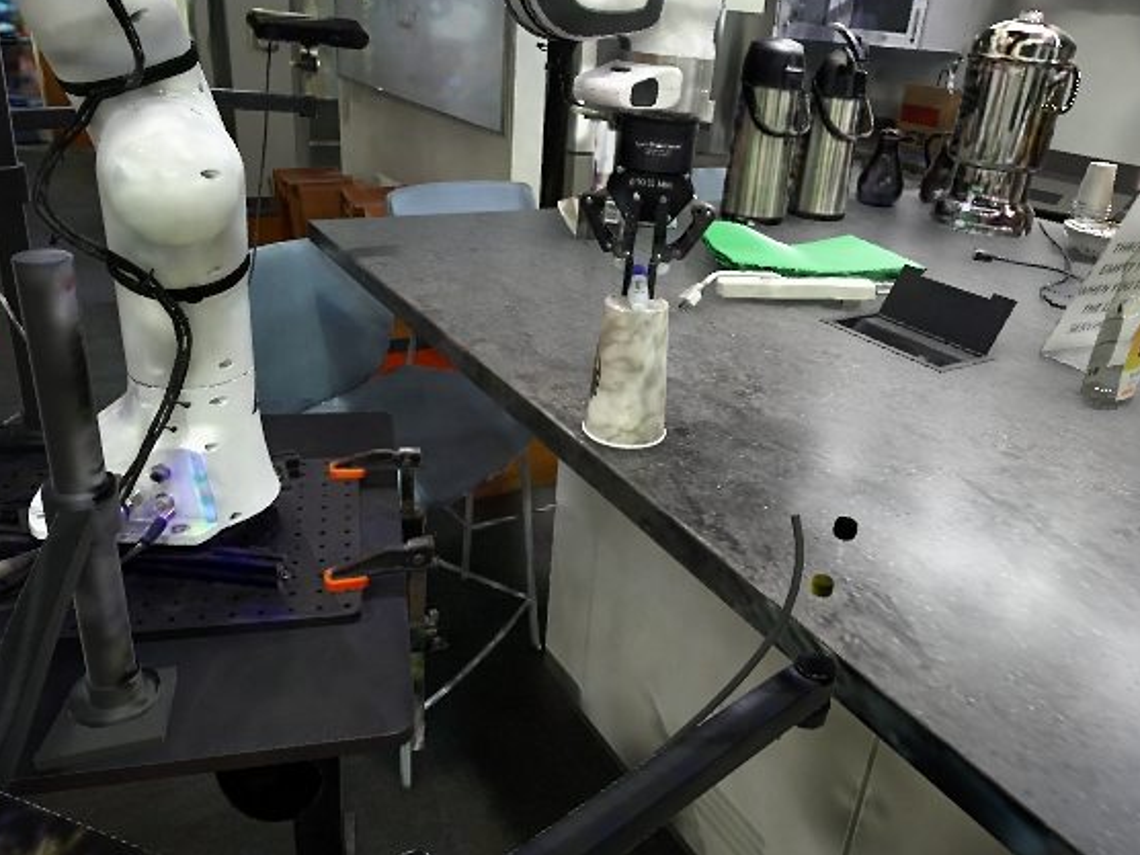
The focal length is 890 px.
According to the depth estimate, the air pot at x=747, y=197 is 1.94 meters from the camera.
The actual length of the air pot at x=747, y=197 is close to 0.38 meters.
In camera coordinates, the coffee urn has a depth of 1.97 meters.
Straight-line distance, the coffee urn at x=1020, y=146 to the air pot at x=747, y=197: 0.63 meters.
